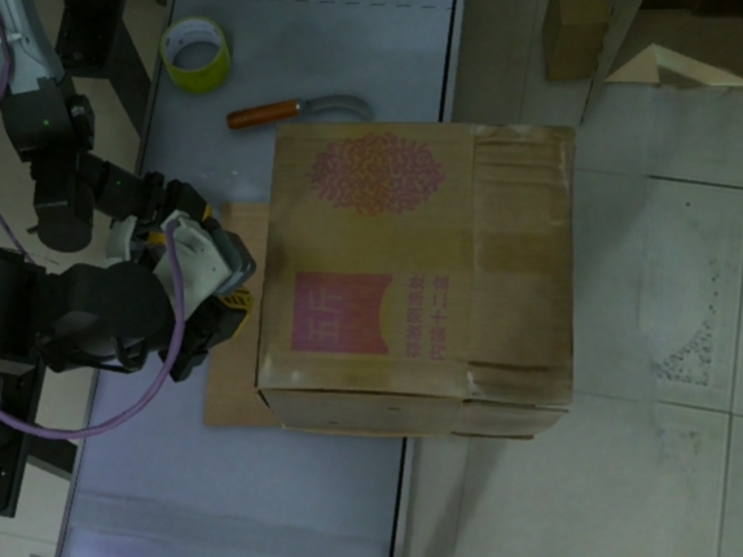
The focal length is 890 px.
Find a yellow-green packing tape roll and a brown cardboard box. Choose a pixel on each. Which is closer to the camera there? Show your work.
Yellow-green packing tape roll: pixel (201, 26), depth: about 117.5 cm
Brown cardboard box: pixel (422, 336), depth: about 85.7 cm
Comparison: 85.7 < 117.5
Closer: brown cardboard box
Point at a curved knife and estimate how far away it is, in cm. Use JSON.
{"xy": [289, 110], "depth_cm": 114.2}
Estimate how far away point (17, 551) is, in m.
1.866
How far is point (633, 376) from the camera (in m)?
1.822
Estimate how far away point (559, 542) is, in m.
1.755
